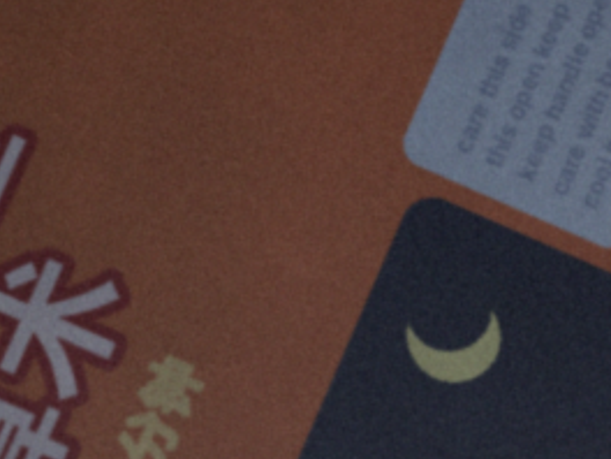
**Question:** How far from the camera would you say the spot at (556, 219) is? (Unit: millimeters)
**Answer:** The depth is 581 millimetres.

**Question:** Depth estimate for the spot at (40, 133), please. (Unit: millimeters)
**Answer:** Estimated at 582 millimetres.

**Question:** How far into the scene is the spot at (214, 188), counting from the camera? (Unit: millimeters)
**Answer:** The spot at (214, 188) sits about 581 millimetres away.

**Question:** What's the distance from my viewpoint to the spot at (547, 79)? (Unit: millimeters)
**Answer:** It's 585 millimetres away.

**Question:** what is distance of the spot at (308, 411) to the camera
(Unit: millimeters)
**Answer:** Around 574 millimetres.

**Question:** What's the depth to the spot at (556, 427)? (Unit: millimeters)
**Answer:** Close to 574 millimetres.

